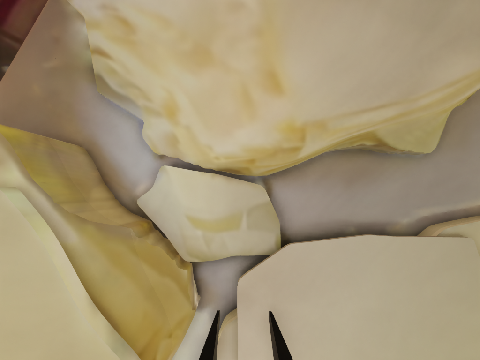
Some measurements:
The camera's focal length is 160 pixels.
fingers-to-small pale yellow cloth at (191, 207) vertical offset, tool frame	Up by 6 centimeters.
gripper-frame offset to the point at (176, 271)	Left by 5 centimeters; up by 2 centimeters; forward by 1 centimeter.
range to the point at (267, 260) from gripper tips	3 centimeters.
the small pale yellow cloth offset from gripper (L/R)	Left by 4 centimeters.
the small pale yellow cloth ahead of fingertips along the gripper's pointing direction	3 centimeters.
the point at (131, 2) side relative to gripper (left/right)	Left.
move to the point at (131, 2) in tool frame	The hand-frame displacement from the fingertips to the point at (131, 2) is 7 centimeters left, 18 centimeters up and 5 centimeters forward.
